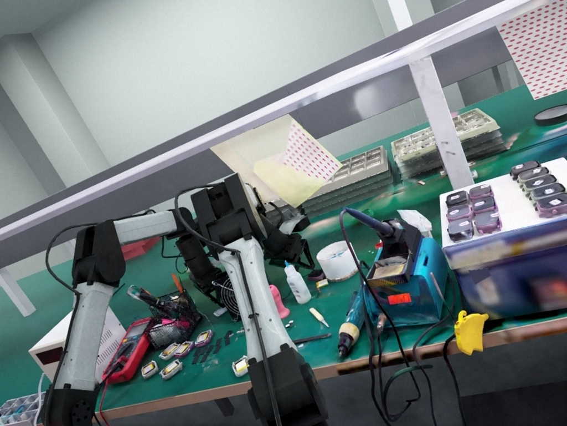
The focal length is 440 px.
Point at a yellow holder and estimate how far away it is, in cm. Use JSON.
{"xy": [465, 340], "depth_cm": 66.7}
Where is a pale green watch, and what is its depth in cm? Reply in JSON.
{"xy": [529, 187], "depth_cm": 70.2}
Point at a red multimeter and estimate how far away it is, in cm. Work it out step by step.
Position in the image: (125, 355)
Edge pixels: (112, 383), (150, 317)
Span in pixels = √((150 − 112)² + (383 − 317)²) = 76 px
True span ≈ 18.3 cm
Depth = focal length × true span ÷ span in pixels = 440 × 18.3 ÷ 76 = 105.9 cm
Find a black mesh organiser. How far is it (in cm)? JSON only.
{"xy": [165, 340], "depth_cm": 112.5}
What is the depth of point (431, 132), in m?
1.485
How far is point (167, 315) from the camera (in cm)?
116.5
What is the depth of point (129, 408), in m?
0.966
